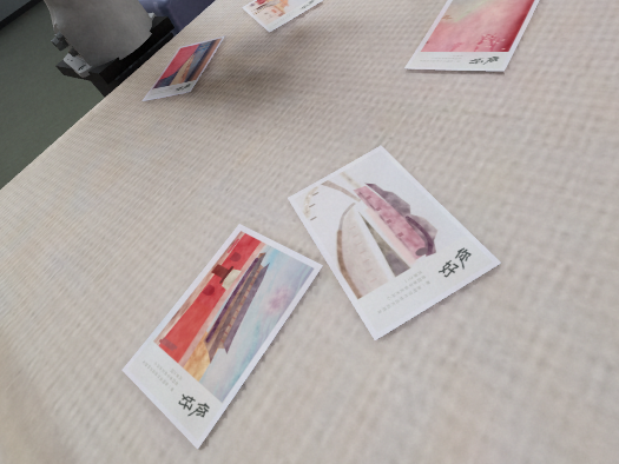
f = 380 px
Query: camera to pixel <212, 269> distance pls
A) 17.1 cm
B) 5.3 cm
C) 30.5 cm
D) 9.5 cm
Result: C) 30.5 cm
Query: what depth is the white postcard at pixel <407, 237> at
A) 48.9 cm
B) 26.6 cm
Result: B) 26.6 cm
Query: Depth to pixel <156, 173>, please.
A) 20.3 cm
B) 9.9 cm
C) 41.5 cm
D) 4.8 cm
Result: C) 41.5 cm
Query: Between the white postcard at pixel <407, 237> and pixel <446, 193>, what's the distance?
A) 9.7 cm
B) 4.7 cm
Result: B) 4.7 cm
Query: Compared with pixel <143, 51>, is pixel <446, 193> closer to the camera?
A) No
B) Yes
Result: B) Yes
Query: What's the depth of pixel <355, 217> in this frame?
A) 20.6 cm
B) 29.0 cm
Result: B) 29.0 cm
